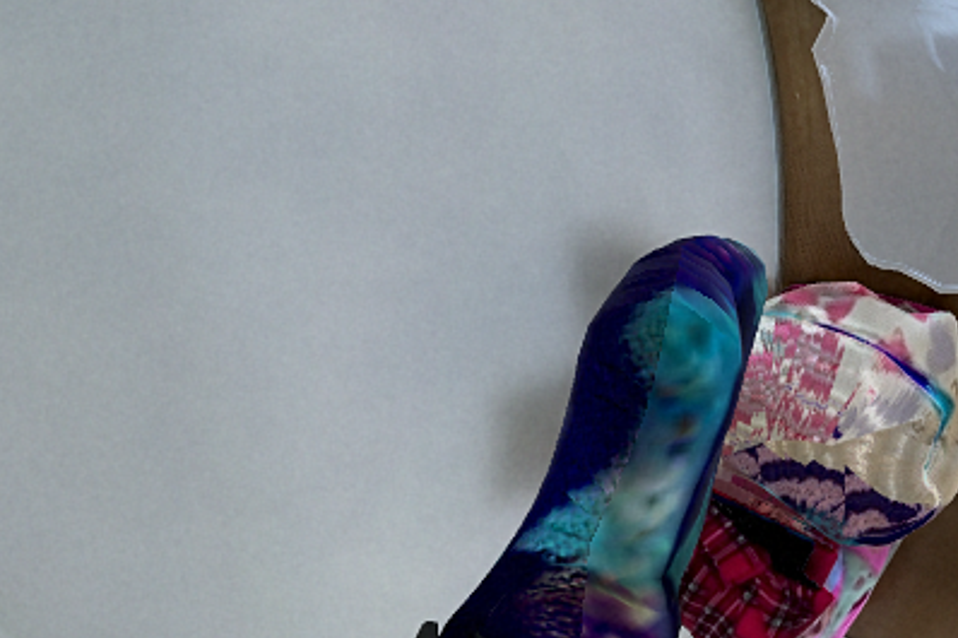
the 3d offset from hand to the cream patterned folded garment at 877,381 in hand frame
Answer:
right by 27.0cm, up by 1.1cm, forward by 11.6cm
